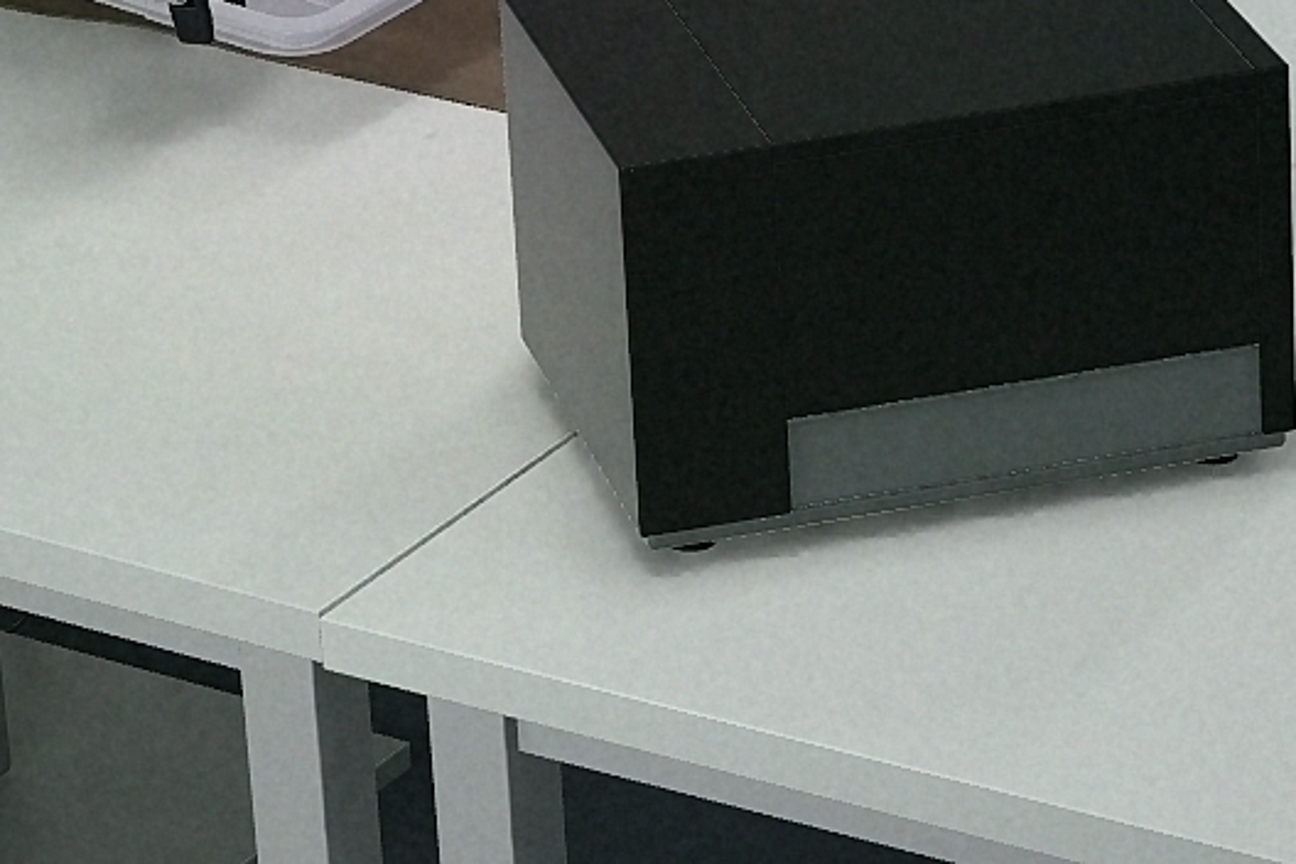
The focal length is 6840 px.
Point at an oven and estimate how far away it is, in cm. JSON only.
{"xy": [995, 298], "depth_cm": 288.9}
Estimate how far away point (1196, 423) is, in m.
2.935
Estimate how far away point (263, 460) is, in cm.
302.7
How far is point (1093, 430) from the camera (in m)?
2.924
